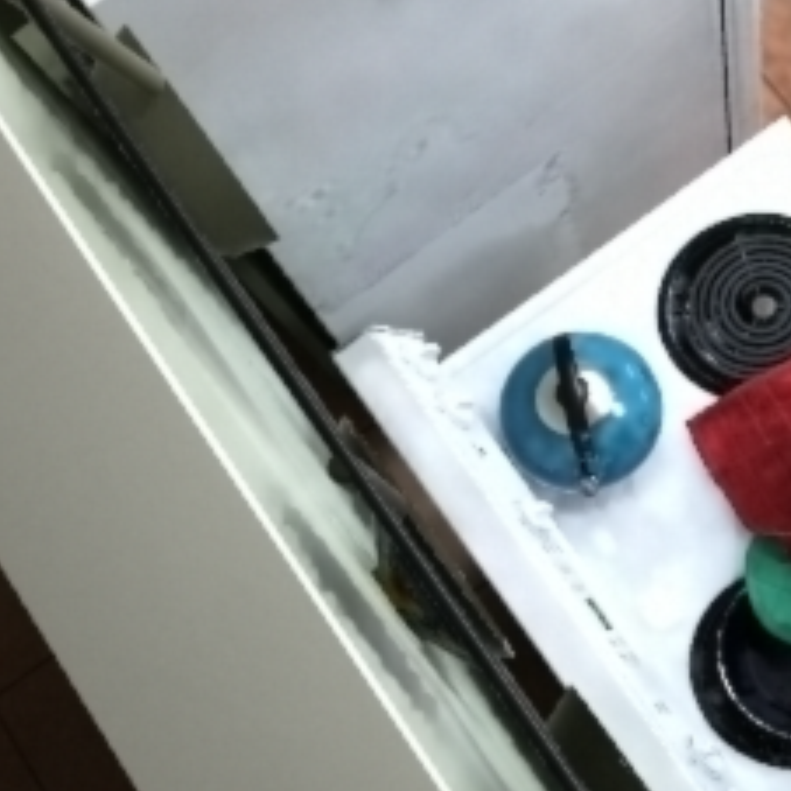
0.1 meters wide hole, the blue kettle at (617, 446) pass or not
Answer:
No
Range to the blue kettle at (617, 446)? Tell me briefly.
Answer:
Depth: 2.25 meters.
